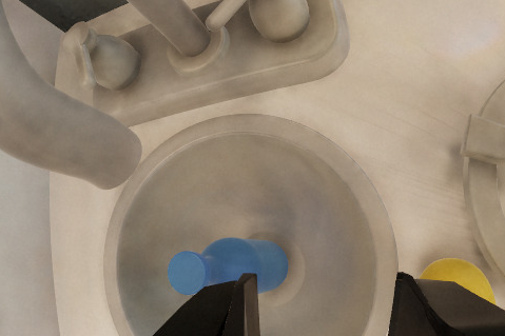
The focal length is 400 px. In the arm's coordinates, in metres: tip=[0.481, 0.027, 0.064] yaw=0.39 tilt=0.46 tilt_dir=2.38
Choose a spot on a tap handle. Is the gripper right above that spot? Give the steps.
Tap handle: at (278, 6)
Where the gripper would land: (356, 279)
Gap right in the image ≈ -0.026 m
Gap up in the image ≈ 0.121 m
Image right, in the arm's axes = (cos(yaw), sin(yaw)) = (cos(0.39), sin(0.39)) = (0.925, 0.380)
Image up, in the arm's axes = (-sin(yaw), cos(yaw)) = (-0.380, 0.925)
Move = gap right * image right + gap up * image up = -0.026 * (0.925, 0.380) + 0.121 * (-0.380, 0.925) = (-0.070, 0.102) m
Goal = tip + move = (0.481, 0.027) + (-0.070, 0.102) = (0.411, 0.129) m
Length of the move = sqrt((-0.070)^2 + 0.102^2) = 0.124 m
Lined up (within 0.02 m)? 0.124 >= 0.02, so no
